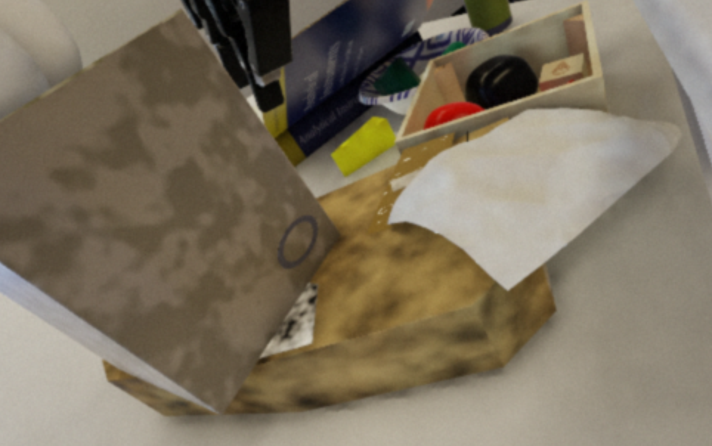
The yellow wedge at <362, 146> is more remote from the camera than the white napkin at <501, 173> by 22 centimetres.
The camera sees the tissue box at <149, 138> at a depth of 17 centimetres.
Comparing pixel <200, 426> with pixel <89, 111>, the object at greater depth is pixel <200, 426>.
Weighing pixel <567, 31> against pixel <423, 254> for camera distance, the nearer is pixel <423, 254>.
Relative to the camera, pixel <520, 139> sits at a depth of 22 centimetres.
The depth of pixel <590, 126> is 21 centimetres.
The distance from the camera to pixel <553, 130> comes out to 22 centimetres.
